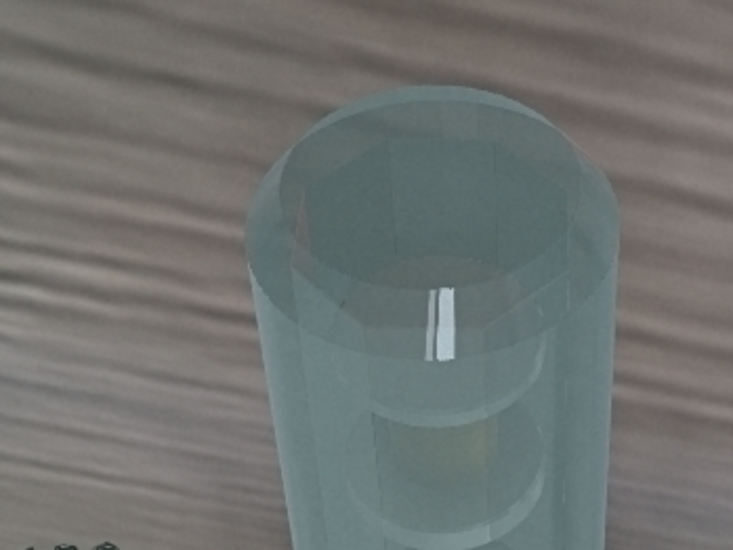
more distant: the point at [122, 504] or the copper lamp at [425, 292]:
the point at [122, 504]
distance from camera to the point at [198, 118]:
145 mm
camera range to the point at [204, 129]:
146 mm
